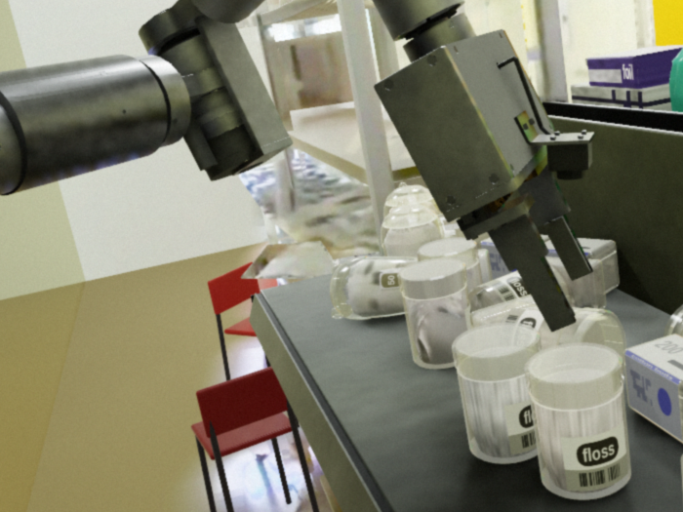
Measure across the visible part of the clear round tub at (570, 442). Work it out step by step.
True size ≈ 5.8 cm
Opposite edges: (537, 450), (628, 442)
Size in pixels = sqrt((628 - 537)^2 + (450 - 442)^2) = 91 px
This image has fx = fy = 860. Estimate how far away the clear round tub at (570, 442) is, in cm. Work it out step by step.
Distance from the camera = focal length * true size / size in pixels = 860 * 5.8 / 91 = 54.8 cm
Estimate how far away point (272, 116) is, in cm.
72.6
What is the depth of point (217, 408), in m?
2.302
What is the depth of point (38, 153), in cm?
57.2
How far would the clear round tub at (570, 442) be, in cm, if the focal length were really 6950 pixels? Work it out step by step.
Distance from the camera = focal length * true size / size in pixels = 6950 * 5.8 / 91 = 443.0 cm
